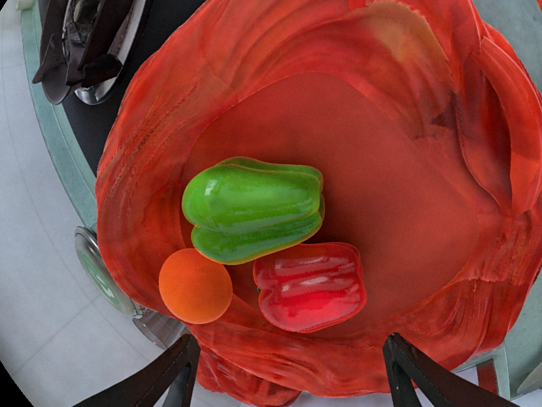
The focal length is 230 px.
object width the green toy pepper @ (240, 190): 7.4 centimeters
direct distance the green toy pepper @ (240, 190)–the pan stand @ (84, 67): 18.4 centimeters
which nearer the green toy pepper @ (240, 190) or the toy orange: the green toy pepper
